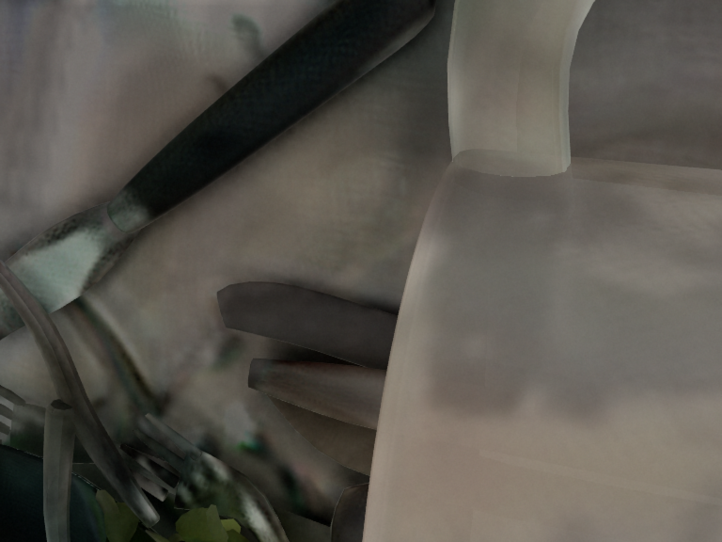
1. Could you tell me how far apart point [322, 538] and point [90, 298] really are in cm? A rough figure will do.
I get 10 centimeters.
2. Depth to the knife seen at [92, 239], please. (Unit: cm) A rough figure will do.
23 centimeters from the camera.
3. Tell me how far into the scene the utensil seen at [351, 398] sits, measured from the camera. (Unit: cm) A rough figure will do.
It's roughly 21 centimeters from the lens.
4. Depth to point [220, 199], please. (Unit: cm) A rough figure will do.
Approximately 22 centimeters.
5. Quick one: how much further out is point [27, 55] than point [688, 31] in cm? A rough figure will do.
6 centimeters more distance.
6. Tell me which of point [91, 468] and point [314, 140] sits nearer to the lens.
point [314, 140]
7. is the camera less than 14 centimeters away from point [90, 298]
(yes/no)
No
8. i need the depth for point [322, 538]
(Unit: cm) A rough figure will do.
Somewhere near 22 centimeters.
